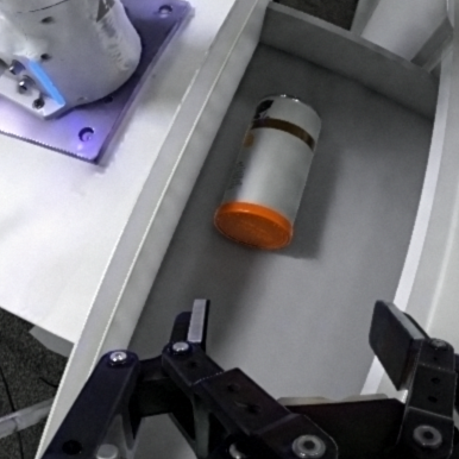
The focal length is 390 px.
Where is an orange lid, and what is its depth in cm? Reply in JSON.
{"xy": [238, 227], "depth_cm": 36.5}
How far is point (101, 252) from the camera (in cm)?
38.5
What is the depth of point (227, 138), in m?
0.409
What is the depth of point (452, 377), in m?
0.084
